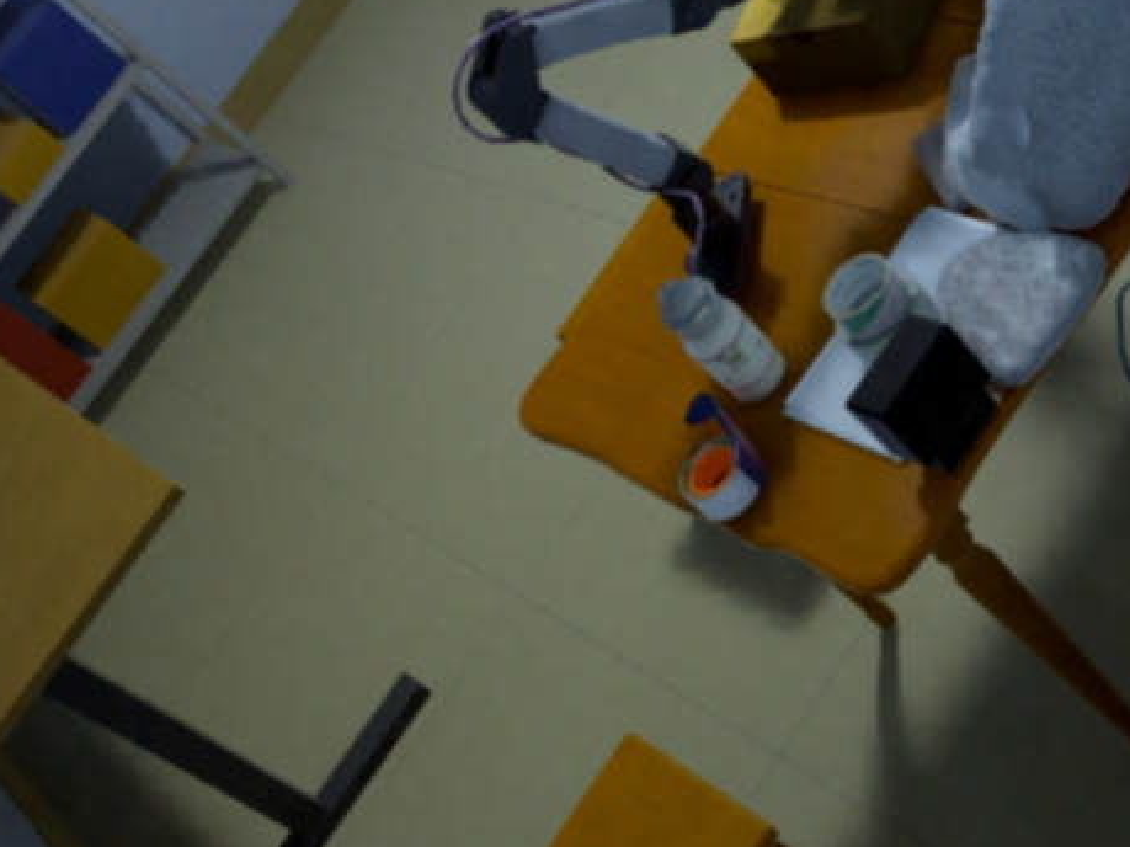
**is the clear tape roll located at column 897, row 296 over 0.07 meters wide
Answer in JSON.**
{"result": true}

